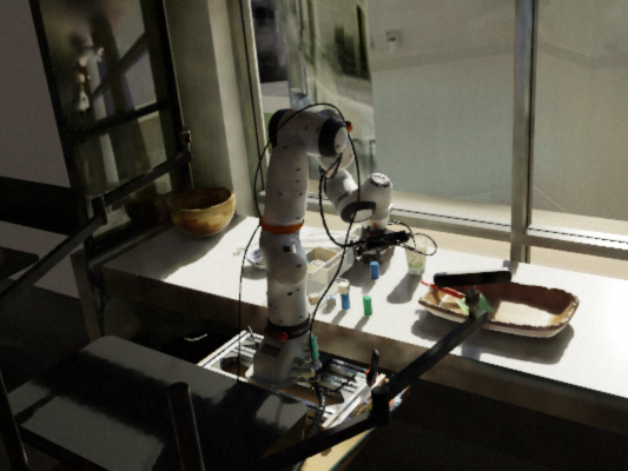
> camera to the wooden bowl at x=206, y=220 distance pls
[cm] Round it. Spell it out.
three hundred five centimetres
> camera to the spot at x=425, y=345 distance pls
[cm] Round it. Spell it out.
two hundred twenty-one centimetres
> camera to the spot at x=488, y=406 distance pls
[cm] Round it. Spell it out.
two hundred eighty-seven centimetres
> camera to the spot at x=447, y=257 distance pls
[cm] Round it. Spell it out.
two hundred seventy-five centimetres
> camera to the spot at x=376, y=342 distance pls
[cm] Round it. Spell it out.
two hundred thirty centimetres
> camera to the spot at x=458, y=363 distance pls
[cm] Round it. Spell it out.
two hundred sixteen centimetres
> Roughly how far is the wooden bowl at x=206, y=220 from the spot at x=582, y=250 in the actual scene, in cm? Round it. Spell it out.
one hundred forty-seven centimetres
